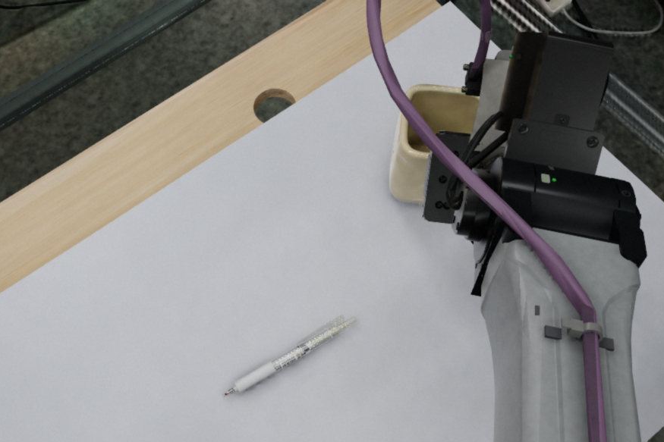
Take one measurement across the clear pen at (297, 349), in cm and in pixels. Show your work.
Real size ≈ 12.2 cm
Edge pixels: (237, 388), (345, 320)
Size in pixels = √((345 - 237)² + (388 - 320)²) = 128 px
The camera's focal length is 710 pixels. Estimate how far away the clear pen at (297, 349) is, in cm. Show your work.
Depth = focal length × real size / size in pixels = 710 × 12.2 / 128 = 67.7 cm
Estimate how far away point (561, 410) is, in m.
0.27
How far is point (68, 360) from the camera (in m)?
0.69
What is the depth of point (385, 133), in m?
0.79
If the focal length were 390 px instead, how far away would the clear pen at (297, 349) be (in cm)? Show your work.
Depth = focal length × real size / size in pixels = 390 × 12.2 / 128 = 37.2 cm
